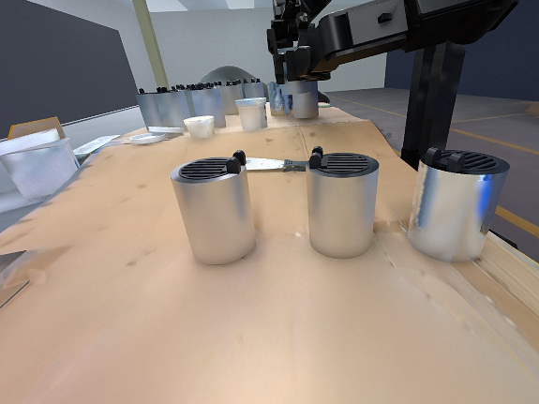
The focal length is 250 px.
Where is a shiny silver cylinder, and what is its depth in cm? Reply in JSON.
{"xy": [442, 182], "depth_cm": 25.6}
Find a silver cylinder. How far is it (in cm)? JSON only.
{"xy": [330, 202], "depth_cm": 27.2}
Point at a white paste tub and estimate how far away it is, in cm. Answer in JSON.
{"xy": [252, 118], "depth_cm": 67.3}
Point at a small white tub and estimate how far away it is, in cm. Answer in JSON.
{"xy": [195, 128], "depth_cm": 64.2}
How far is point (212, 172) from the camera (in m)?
0.28
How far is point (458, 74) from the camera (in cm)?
79.5
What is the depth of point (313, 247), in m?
0.33
